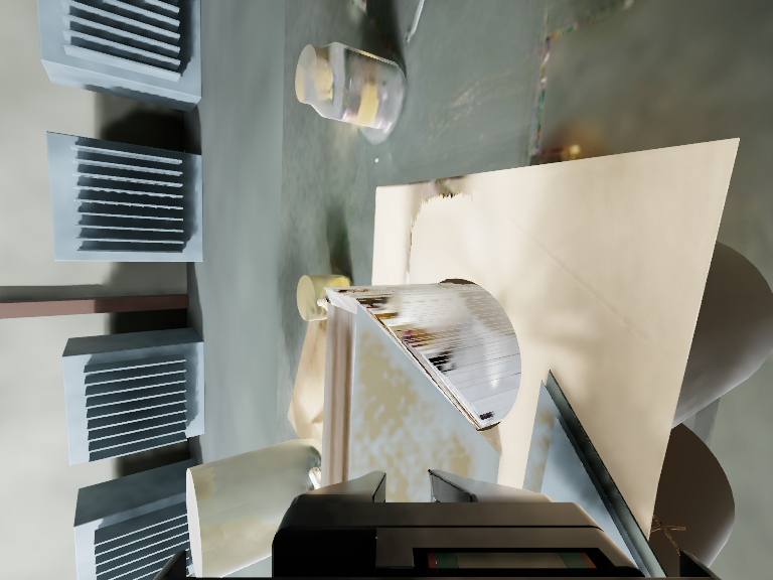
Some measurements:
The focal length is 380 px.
(1) Does the grey metal sheet @ 532,464 appear on the left or right relative to the tool tip?
Solution: Right
(2) Say the move that gets the fingers lined up with pixel 492,354. A rough figure will do. Don't use digits.
Solution: Five centimetres to the right, four centimetres up
(3) depth of the grey metal sheet @ 532,464
A rough figure will do. Don't use digits.
Solution: Twenty-one centimetres
(4) Find the gripper-frame vertical offset from the pointing axis to pixel 459,306. A rough figure will do. Don't use digits.
Solution: Seven centimetres up
(5) How far from the tips of my gripper is pixel 546,432? A rough figure will do. Don't use digits.
Solution: Nine centimetres
(6) How far laterally do the gripper fingers have to travel to be aligned with pixel 459,306? A rough figure will do. Don't use digits.
Solution: Four centimetres to the right
